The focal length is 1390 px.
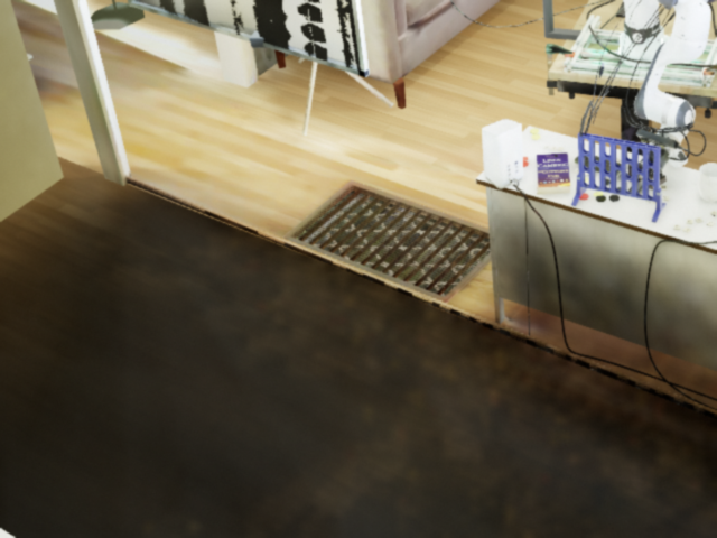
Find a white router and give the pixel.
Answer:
(496, 155)

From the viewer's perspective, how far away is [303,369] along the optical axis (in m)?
4.893

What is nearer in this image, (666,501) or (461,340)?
(666,501)

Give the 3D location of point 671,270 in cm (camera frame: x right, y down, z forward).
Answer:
(97.7, 0.5, 433.2)

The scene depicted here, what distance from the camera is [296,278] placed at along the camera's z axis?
5.301 metres

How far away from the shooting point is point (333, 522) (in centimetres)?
432.1

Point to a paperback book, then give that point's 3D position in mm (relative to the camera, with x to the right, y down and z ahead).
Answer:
(557, 179), at (643, -288, 4494)

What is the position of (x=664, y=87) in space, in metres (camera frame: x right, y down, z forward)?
(1.044, -0.616, 4.731)

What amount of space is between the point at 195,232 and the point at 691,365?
6.777 feet

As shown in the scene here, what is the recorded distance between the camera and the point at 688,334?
4.447m

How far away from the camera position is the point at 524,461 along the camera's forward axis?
14.534ft

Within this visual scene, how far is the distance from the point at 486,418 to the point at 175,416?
3.514 feet

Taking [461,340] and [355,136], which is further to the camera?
[355,136]

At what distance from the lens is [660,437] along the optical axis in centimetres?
444.1

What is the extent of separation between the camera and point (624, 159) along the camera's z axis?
4.268 m

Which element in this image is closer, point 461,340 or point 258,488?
point 258,488

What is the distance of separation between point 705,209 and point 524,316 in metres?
0.883

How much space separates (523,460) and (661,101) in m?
1.220

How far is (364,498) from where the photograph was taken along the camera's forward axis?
4.386 metres
